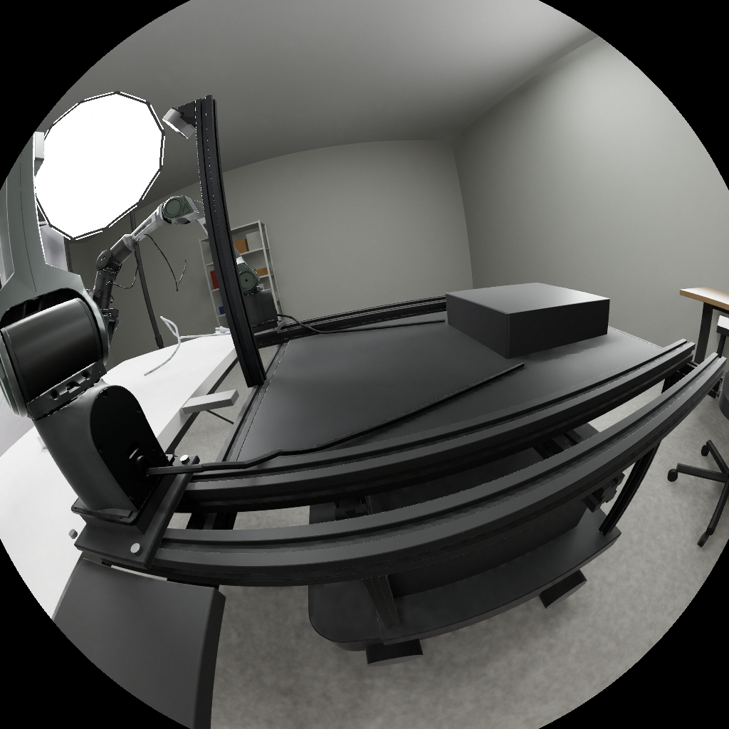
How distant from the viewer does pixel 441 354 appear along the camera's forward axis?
433 millimetres

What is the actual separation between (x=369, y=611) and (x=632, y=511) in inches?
40.15

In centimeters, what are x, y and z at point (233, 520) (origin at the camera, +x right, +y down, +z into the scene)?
(-12.6, 15.0, 21.8)

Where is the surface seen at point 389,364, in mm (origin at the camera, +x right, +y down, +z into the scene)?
(39, 1, 427)

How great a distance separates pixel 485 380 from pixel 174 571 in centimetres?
36.5

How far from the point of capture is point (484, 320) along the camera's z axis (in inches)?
16.32

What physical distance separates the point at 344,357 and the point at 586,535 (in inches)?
29.27

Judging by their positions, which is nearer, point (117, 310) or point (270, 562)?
point (270, 562)

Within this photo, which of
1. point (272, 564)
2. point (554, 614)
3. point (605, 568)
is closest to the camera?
point (272, 564)

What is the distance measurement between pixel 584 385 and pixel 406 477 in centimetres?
20.9

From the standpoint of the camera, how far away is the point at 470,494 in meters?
0.151

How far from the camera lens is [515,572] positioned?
1.441ft

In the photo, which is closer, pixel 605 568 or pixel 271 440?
pixel 271 440

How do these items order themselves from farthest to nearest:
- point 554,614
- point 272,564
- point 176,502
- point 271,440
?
point 554,614
point 271,440
point 176,502
point 272,564

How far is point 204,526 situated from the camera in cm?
18.1

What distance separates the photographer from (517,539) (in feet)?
1.406

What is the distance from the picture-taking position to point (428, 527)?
14.1 centimetres

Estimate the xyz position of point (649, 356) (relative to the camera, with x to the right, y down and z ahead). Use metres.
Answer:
(0.390, -0.011, 0.237)

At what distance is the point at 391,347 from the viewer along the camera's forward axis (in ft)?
1.639

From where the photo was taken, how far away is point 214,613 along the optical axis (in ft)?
0.314

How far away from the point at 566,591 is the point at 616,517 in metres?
0.236

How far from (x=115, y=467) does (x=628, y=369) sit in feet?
1.616

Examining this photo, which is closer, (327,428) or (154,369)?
(327,428)
